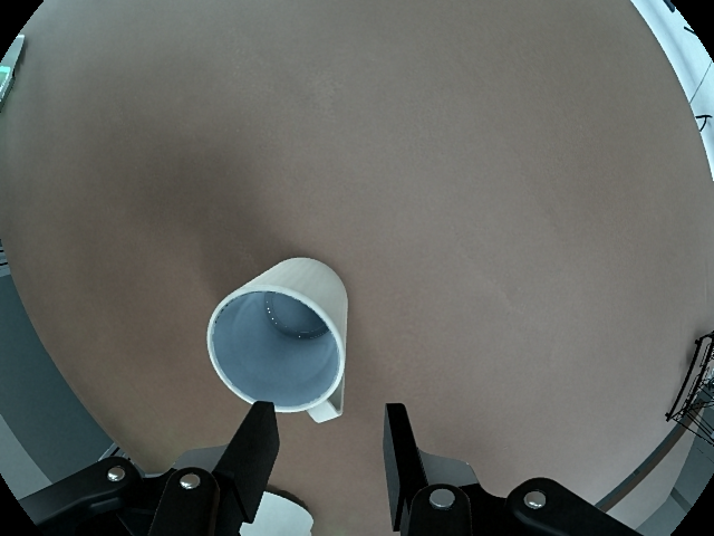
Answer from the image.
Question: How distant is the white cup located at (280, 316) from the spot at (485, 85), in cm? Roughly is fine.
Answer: Estimated: 29 centimetres.

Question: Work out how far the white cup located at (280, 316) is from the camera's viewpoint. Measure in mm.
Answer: I'd estimate 240 millimetres.

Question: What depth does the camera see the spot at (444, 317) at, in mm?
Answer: Estimated at 251 millimetres.

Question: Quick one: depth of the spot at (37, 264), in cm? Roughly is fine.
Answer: Depth: 24 centimetres.

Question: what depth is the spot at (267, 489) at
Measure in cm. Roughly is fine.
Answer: The camera is 30 centimetres from the spot at (267, 489).

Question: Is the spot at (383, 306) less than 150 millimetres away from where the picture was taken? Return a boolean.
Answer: False

